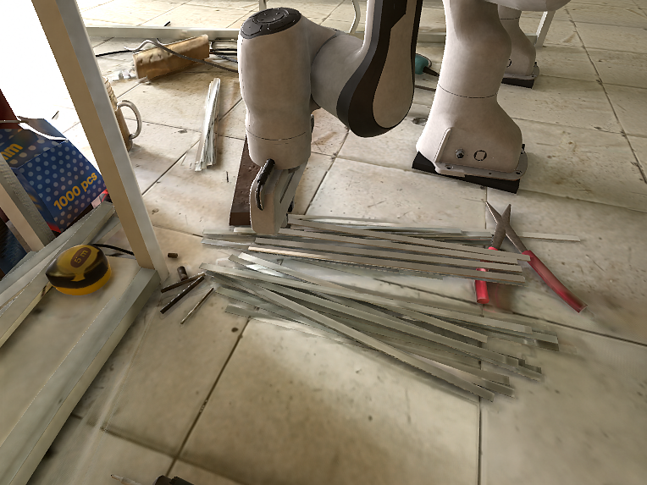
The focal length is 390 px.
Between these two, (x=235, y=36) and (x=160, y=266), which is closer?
(x=160, y=266)

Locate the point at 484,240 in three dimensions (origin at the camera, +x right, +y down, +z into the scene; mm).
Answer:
(268, -3, 653)

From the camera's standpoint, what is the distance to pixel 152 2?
165.7cm

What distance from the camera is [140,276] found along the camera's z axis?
0.548m

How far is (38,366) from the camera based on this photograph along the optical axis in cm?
45.2

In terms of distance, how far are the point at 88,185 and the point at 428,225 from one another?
0.572 meters

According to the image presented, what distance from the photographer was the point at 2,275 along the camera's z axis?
57.2 cm

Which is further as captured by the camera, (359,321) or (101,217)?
(101,217)

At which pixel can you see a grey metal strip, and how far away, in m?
(263, 305), 0.554 m

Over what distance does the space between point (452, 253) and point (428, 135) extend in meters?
0.291

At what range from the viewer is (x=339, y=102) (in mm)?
465

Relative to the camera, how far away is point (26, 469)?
38.4 cm

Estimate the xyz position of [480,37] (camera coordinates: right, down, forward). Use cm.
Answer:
(25.8, -33.6, 64.6)

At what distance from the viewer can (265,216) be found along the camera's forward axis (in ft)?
1.713

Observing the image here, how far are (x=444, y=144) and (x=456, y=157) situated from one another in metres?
0.040

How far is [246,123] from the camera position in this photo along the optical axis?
51.5 centimetres

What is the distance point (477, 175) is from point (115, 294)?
25.66 inches

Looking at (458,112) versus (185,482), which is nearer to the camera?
(185,482)
